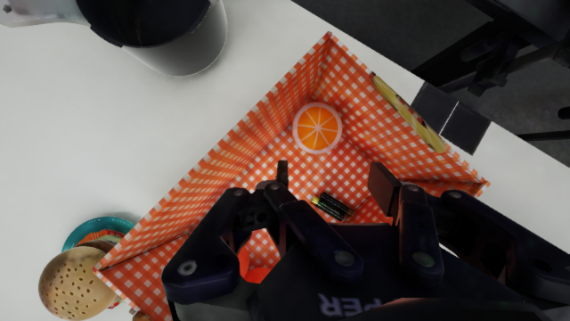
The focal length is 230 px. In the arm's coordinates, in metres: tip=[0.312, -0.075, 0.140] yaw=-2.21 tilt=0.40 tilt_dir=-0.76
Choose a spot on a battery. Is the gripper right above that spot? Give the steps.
Battery: pixel (343, 209)
Going straight down, the gripper lands at: (306, 165)
Gap right in the picture ≈ 0.043 m
Gap up in the picture ≈ -0.051 m
Picture right, in the arm's axes = (cos(yaw), sin(yaw)) = (cos(-2.21), sin(-2.21)) = (-0.597, -0.803)
Picture up, in the arm's axes = (-sin(yaw), cos(yaw)) = (0.803, -0.597)
Move = gap right × picture right + gap up × picture up = 0.043 × (-0.597, -0.803) + (-0.051) × (0.803, -0.597) = (-0.067, -0.004) m
Goal = tip + move = (0.312, -0.075) + (-0.067, -0.004) = (0.245, -0.079) m
Distance to move = √((-0.067)² + (-0.004)²) = 0.067 m
Lined up (within 0.02 m)? 0.067 ≥ 0.02, so no
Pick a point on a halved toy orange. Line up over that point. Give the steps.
Halved toy orange: pixel (323, 133)
Going straight down, the gripper lands at: (306, 165)
Gap right in the picture ≈ 0.012 m
Gap up in the picture ≈ 0.034 m
Picture right, in the arm's axes = (cos(yaw), sin(yaw)) = (cos(-2.21), sin(-2.21)) = (-0.597, -0.803)
Picture up, in the arm's axes = (-sin(yaw), cos(yaw)) = (0.803, -0.597)
Move = gap right × picture right + gap up × picture up = 0.012 × (-0.597, -0.803) + 0.034 × (0.803, -0.597) = (0.020, -0.030) m
Goal = tip + move = (0.312, -0.075) + (0.020, -0.030) = (0.332, -0.105) m
Distance to move = √(0.020² + (-0.030)²) = 0.036 m
Lined up before moving (within 0.02 m)? 0.036 ≥ 0.02, so no
